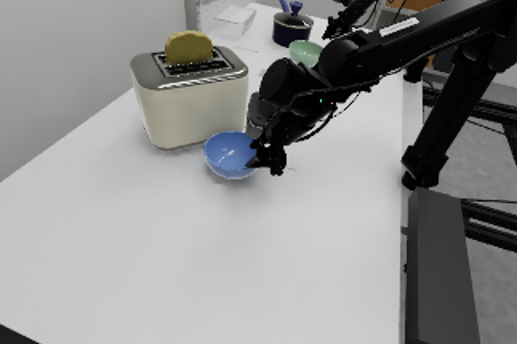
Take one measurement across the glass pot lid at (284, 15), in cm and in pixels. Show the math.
Physical size ≈ 13.1 cm
Opposite edges: (273, 15), (305, 15)
Size in the image = 305 - 273 = 32 px
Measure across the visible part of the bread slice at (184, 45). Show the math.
Physical size ≈ 9.9 cm
Opposite edges: (164, 48), (210, 43)
Size in the image = sqrt((210 - 164)^2 + (48 - 43)^2) = 46 px
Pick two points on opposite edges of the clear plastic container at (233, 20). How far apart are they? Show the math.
Physical size ≈ 17.1 cm
Opposite edges: (214, 15), (252, 25)
Size in the image = sqrt((252 - 214)^2 + (25 - 15)^2) = 39 px
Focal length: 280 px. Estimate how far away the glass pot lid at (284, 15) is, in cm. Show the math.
Distance = focal length * physical size / size in the image = 280 * 13.1 / 32 = 114.6 cm
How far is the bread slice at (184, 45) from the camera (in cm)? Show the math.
Distance = focal length * physical size / size in the image = 280 * 9.9 / 46 = 60.3 cm
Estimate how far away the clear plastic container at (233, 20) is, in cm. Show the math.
Distance = focal length * physical size / size in the image = 280 * 17.1 / 39 = 122.8 cm
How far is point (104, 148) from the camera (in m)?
0.663
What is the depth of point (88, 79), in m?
1.238
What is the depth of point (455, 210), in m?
0.588
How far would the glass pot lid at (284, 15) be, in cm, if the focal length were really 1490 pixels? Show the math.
Distance = focal length * physical size / size in the image = 1490 * 13.1 / 32 = 610.0 cm
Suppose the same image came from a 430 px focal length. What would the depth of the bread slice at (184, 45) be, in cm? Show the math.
Distance = focal length * physical size / size in the image = 430 * 9.9 / 46 = 92.5 cm
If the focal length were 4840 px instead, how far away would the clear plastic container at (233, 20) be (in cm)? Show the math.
Distance = focal length * physical size / size in the image = 4840 * 17.1 / 39 = 2122.2 cm
